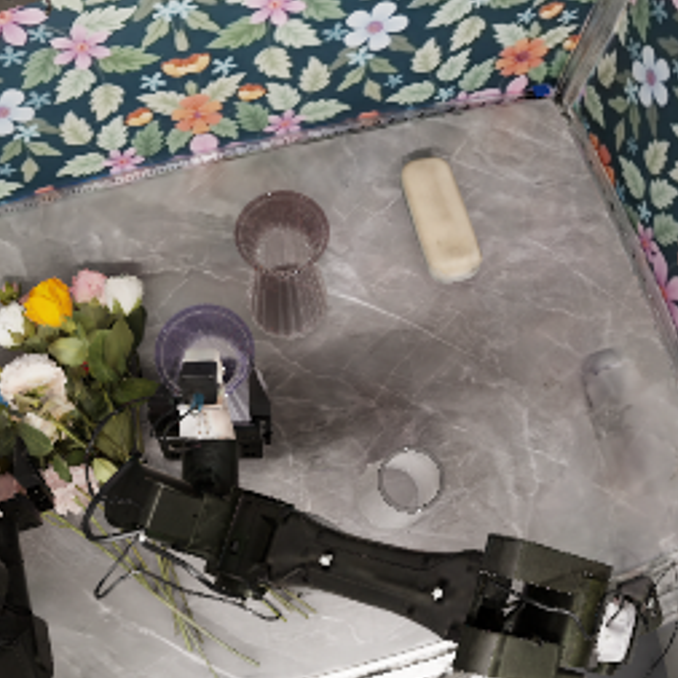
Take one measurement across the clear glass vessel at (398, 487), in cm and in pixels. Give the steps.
Actual span: about 6.4 cm
Edges: (378, 463), (422, 514)
Apparent span = sqrt((422 - 378)^2 + (514 - 463)^2) = 67 px
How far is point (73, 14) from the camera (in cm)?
69.2
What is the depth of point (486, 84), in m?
1.028
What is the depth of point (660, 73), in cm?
83.8
